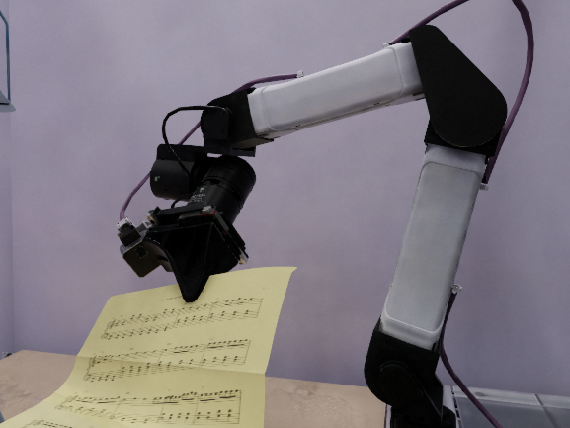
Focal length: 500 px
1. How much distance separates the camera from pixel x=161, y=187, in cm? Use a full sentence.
Relative to the camera, pixel x=161, y=187 sits at a depth of 60.6 cm.
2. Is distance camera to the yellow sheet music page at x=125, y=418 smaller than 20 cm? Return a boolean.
false
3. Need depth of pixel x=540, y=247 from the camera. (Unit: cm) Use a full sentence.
Measured from the camera, pixel x=540, y=247 is 80.5 cm away.
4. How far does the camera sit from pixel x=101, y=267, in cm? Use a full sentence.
The depth of pixel x=101, y=267 is 97.3 cm.
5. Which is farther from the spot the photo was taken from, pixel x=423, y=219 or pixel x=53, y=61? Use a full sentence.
Out of pixel x=423, y=219 and pixel x=53, y=61, the one further from the camera is pixel x=53, y=61.
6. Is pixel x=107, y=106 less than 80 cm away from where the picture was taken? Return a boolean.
false
